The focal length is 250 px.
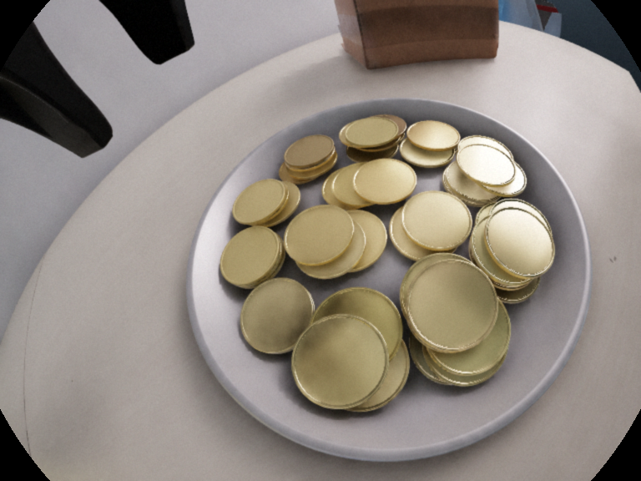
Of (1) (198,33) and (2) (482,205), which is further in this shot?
(1) (198,33)

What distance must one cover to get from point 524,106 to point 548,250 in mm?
167

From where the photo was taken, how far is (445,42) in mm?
205

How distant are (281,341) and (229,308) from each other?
0.033m

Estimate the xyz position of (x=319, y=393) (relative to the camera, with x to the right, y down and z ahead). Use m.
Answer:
(0.000, 0.051, 0.072)

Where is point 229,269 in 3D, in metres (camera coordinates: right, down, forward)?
(-0.045, 0.014, 0.117)

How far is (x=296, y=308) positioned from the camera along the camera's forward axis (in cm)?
9.9

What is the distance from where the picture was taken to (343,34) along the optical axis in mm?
282

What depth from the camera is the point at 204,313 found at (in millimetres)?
99

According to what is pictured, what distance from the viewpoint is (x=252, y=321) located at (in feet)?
0.329

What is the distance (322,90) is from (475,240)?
227mm

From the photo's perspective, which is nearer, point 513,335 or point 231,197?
point 513,335

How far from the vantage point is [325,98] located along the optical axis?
0.722ft

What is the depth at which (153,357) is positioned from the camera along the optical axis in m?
0.109

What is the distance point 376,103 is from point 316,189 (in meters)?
0.083

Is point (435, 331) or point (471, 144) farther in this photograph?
point (471, 144)

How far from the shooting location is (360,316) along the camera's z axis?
0.086 meters
